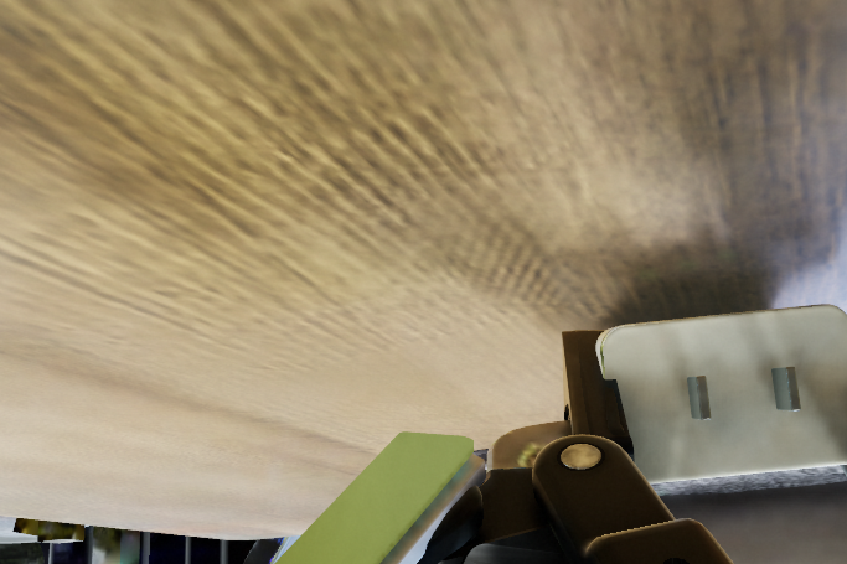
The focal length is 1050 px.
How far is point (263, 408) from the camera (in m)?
0.25
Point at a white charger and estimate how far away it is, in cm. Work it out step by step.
Pixel: (774, 404)
Opposite edges: (724, 313), (741, 474)
Apparent size = √((741 - 724)² + (474 - 313)²) = 162 px
Actual size ≈ 2.3 cm
Depth = focal length · actual size / apparent size = 1050 · 2.3 / 162 = 14.9 cm
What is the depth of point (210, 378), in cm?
21.6
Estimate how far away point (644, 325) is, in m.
0.15
